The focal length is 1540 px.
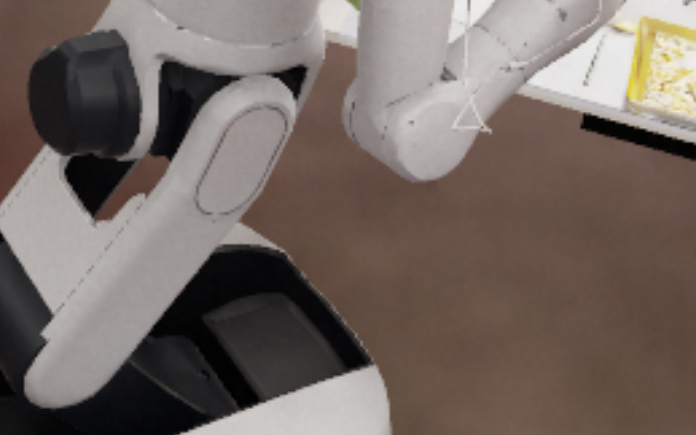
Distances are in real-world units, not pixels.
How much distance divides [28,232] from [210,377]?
432 mm

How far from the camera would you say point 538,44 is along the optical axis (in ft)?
5.18

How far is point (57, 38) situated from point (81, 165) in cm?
130.0

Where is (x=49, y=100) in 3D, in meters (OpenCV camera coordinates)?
(-0.338, -0.132, 1.732)

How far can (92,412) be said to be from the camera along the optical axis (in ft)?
6.52

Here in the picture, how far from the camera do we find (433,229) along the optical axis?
9.504 feet

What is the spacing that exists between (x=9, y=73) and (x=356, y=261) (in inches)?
33.28

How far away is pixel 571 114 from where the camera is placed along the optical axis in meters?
3.20

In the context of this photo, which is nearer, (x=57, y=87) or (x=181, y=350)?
(x=57, y=87)

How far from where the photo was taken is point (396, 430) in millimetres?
2532

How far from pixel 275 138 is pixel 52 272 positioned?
1.059 ft

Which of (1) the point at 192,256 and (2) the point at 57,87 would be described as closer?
(2) the point at 57,87

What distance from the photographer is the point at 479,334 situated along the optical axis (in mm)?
2713

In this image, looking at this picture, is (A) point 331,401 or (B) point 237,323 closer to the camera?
(A) point 331,401

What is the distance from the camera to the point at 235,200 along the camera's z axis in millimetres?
1841

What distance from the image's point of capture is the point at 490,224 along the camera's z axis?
9.596 ft

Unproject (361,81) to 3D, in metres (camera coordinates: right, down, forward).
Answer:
(0.013, -0.134, 1.531)
